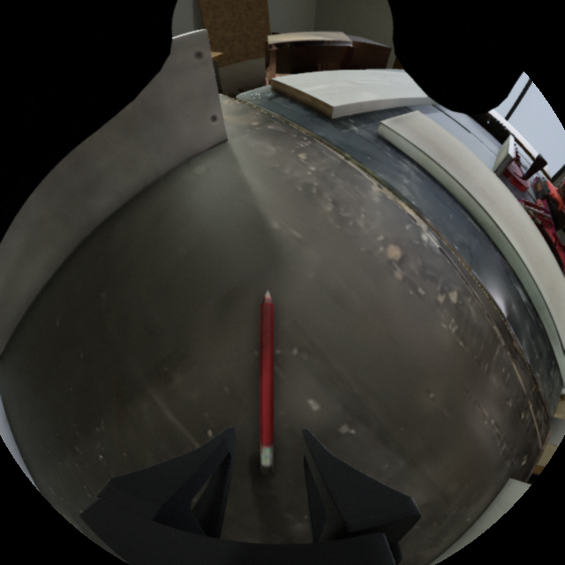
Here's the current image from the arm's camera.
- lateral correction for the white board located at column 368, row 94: Right.
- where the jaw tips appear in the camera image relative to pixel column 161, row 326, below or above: Below.
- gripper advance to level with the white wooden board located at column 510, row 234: 5.9 cm.
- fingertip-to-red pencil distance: 4.3 cm.
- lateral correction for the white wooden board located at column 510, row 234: Right.
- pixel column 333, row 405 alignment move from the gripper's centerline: 3.8 cm to the right, 0.6 cm up.
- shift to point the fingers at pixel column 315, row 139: 4.3 cm to the right, 22.8 cm up.
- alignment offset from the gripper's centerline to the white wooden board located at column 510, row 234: 26.4 cm to the right, 13.3 cm up.
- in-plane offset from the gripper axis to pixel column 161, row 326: 7.5 cm to the left, 5.1 cm up.
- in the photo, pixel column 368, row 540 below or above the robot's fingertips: Below.
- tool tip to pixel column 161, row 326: 9.8 cm.
